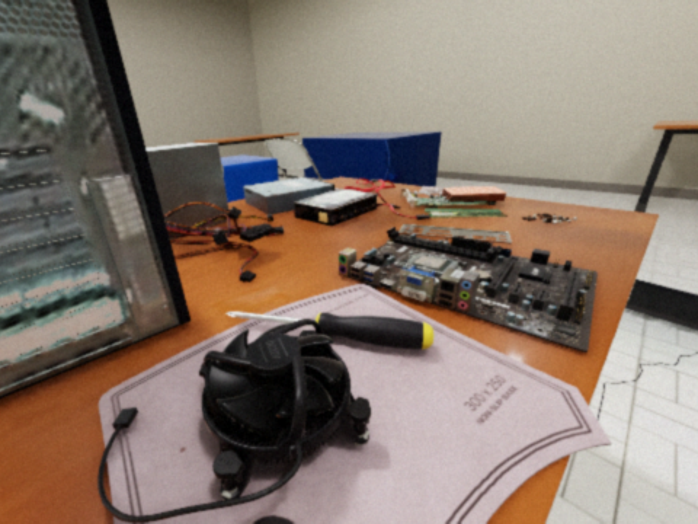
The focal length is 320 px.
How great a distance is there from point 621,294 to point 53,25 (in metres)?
0.53

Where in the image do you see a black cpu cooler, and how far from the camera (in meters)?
[242, 406], 0.159 meters

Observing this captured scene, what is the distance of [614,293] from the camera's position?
366 millimetres

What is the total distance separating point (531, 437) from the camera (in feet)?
0.67

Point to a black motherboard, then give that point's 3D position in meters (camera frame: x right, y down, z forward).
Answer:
(447, 265), at (0.114, 0.004, 0.406)

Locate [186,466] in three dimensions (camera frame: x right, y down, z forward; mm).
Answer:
(-95, 118, 173)

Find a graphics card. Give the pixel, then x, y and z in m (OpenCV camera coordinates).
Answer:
(470, 194), at (0.234, -0.136, 0.673)

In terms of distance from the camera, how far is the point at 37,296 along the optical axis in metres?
0.20

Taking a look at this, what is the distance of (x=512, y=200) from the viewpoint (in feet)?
2.38

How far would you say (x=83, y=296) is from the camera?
0.22 m

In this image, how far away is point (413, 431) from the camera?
0.20m

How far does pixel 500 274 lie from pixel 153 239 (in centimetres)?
35.5

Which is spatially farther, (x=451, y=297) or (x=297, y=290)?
(x=297, y=290)

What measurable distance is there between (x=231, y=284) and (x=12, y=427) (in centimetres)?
22.3

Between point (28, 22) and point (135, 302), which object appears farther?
point (135, 302)

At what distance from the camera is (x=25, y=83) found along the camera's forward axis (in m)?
0.17

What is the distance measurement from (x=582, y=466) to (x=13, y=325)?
129.6cm

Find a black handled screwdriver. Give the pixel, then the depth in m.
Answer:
[415,339], 0.258 m

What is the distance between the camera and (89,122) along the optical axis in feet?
0.65

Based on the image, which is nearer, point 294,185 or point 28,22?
point 28,22

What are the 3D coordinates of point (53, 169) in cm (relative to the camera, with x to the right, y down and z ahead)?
(-20.3, -6.3, 19.1)
